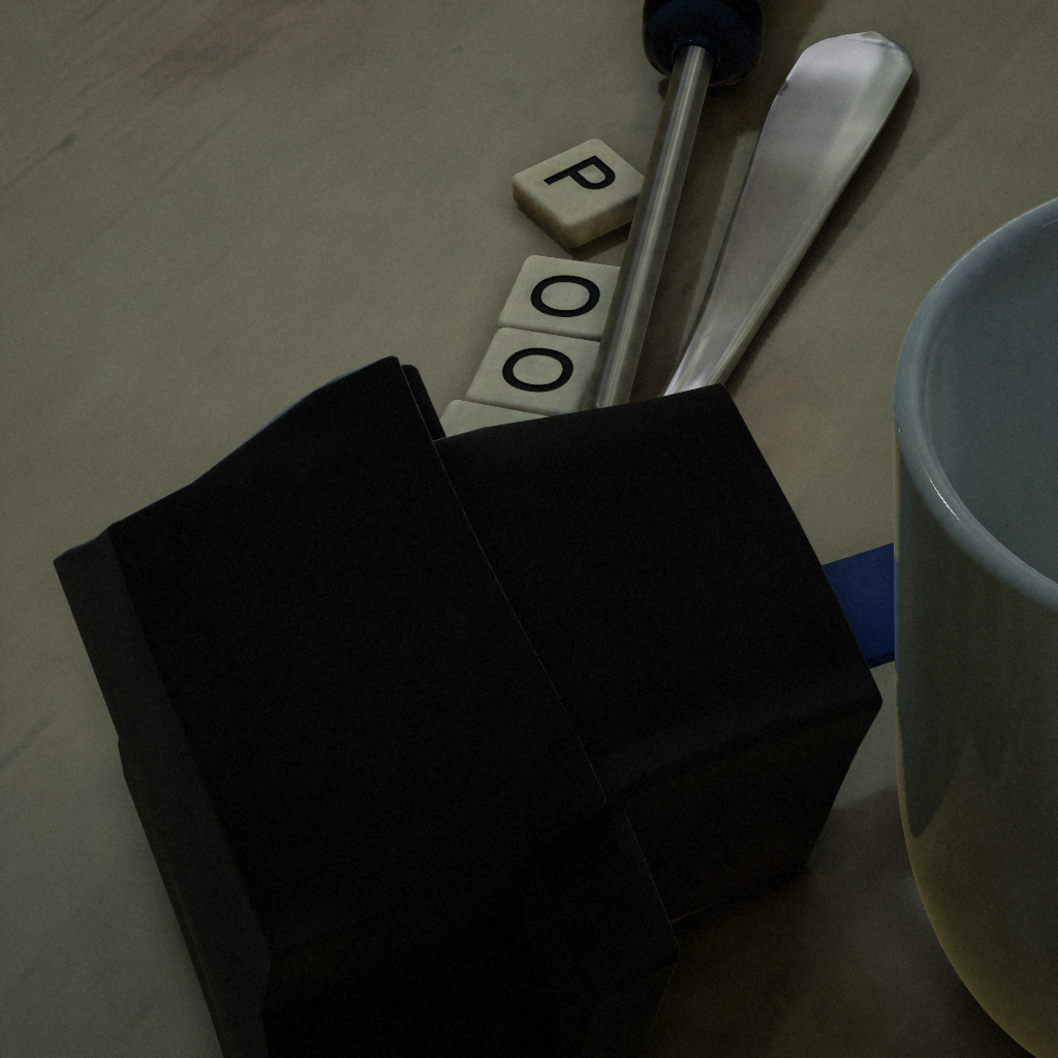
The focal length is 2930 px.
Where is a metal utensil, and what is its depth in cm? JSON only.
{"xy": [759, 261], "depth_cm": 49.5}
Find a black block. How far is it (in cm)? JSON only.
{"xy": [505, 674], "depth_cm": 36.0}
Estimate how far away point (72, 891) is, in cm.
41.3
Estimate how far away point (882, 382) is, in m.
0.478
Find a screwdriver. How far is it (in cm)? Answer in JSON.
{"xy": [718, 38], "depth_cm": 52.4}
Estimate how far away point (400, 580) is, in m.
0.366
